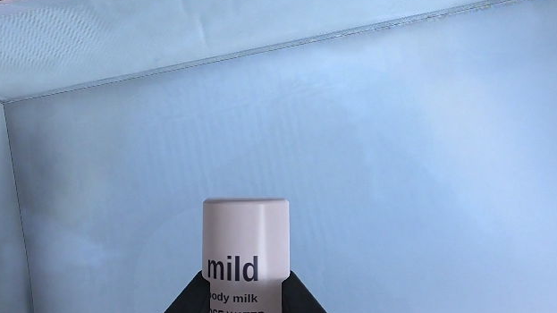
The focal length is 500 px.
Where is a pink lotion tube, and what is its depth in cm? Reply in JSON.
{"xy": [229, 230], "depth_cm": 10.4}
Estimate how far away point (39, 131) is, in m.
0.220
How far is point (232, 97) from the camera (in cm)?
22.3
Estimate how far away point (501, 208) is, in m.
0.214
